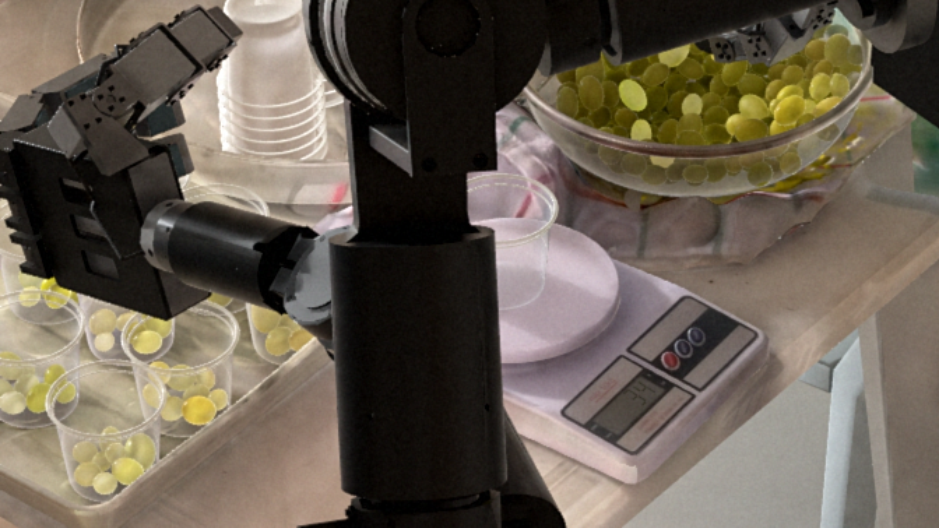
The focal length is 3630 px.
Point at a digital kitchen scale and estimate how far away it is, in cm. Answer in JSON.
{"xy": [593, 348], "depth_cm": 235.6}
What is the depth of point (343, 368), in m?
1.761
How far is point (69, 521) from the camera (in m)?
2.242
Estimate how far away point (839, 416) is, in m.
2.865
